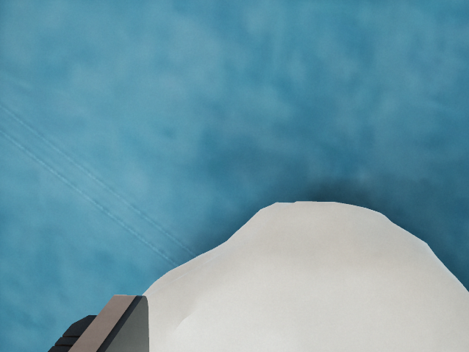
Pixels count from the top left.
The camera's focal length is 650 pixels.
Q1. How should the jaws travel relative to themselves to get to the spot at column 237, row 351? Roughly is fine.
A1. 3 cm left, 3 cm down and 5 cm forward in the hand's frame.

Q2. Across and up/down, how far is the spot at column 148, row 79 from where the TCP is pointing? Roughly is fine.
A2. Translate 8 cm left and 5 cm up.

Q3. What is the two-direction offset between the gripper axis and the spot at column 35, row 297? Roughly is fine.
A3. To line the gripper up with the spot at column 35, row 297 in its own frame, it should move 14 cm left and 5 cm down.

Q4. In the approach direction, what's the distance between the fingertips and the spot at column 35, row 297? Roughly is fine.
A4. 15 cm or so.

